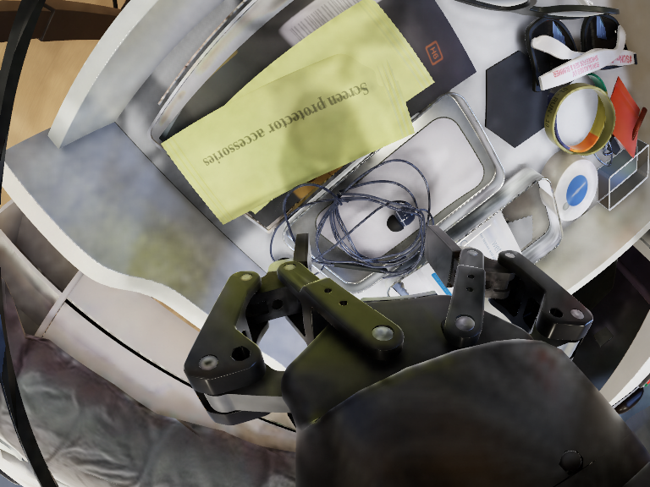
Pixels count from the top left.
> Estimate how far from the lens the yellow sachet seen at (377, 43) is.
Options: 918 mm | 119 mm | 236 mm | 465 mm
119 mm
> Report the depth difference of the spot at (166, 369) with respect to the earphones seen at (402, 217).
Options: 721 mm | 3274 mm | 1977 mm | 1194 mm
721 mm
> Any idea how far the earphones seen at (402, 217) is from the yellow sachet seen at (377, 43)?
Options: 194 mm | 110 mm
110 mm
> Who's farther from the camera here, the spot at (465, 143) or the spot at (327, 298)?
Options: the spot at (327, 298) | the spot at (465, 143)
the spot at (465, 143)
> From where this photo was taken, how far away is the spot at (536, 51)?
Options: 180 mm | 118 mm
118 mm
